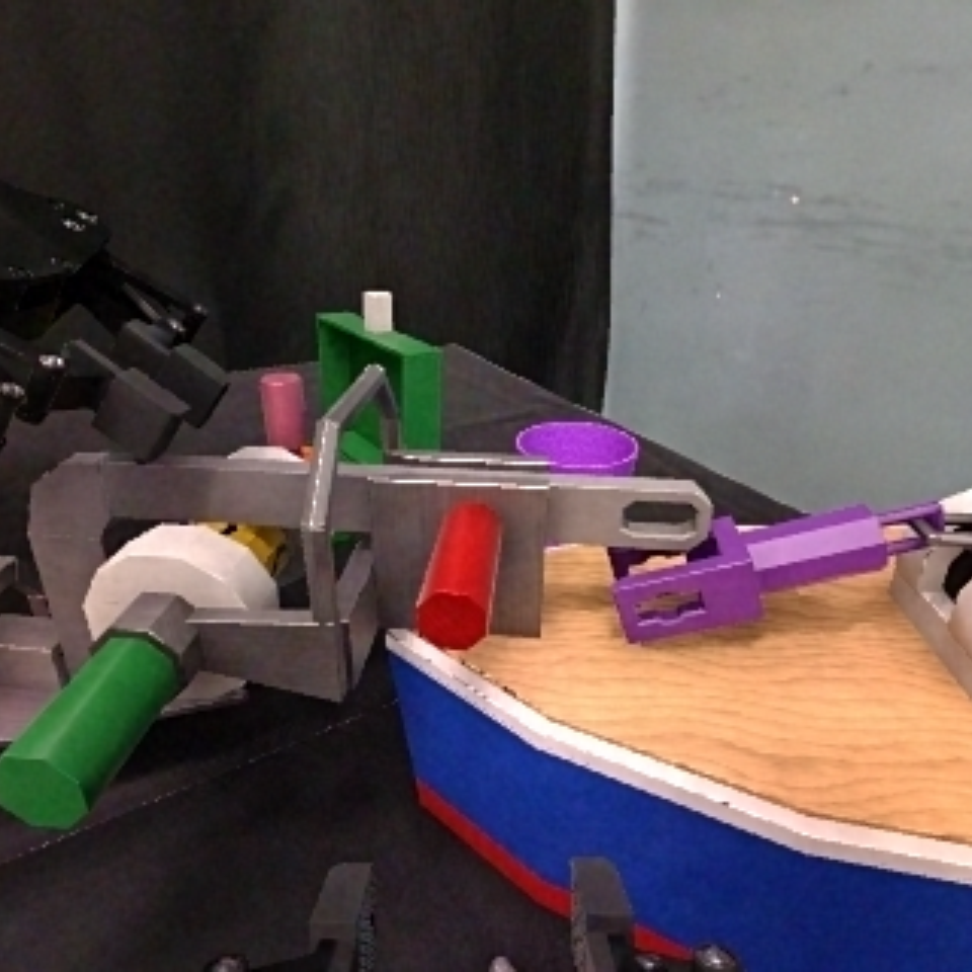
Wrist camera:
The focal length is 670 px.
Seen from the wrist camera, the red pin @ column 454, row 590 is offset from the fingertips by 0.4 centimeters left.
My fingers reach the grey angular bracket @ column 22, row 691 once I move 16.1 centimeters left, 1.1 centimeters up and 11.5 centimeters forward.
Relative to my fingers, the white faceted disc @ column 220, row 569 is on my left.
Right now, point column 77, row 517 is 16.7 centimeters from the gripper tips.
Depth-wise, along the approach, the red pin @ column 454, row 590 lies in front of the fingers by 2.0 centimeters.
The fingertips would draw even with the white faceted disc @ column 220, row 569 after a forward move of 5.0 centimeters.
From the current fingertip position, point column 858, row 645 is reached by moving 11.5 centimeters right, 3.5 centimeters up and 7.7 centimeters forward.
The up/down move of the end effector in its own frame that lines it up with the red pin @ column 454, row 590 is 5.8 centimeters up.
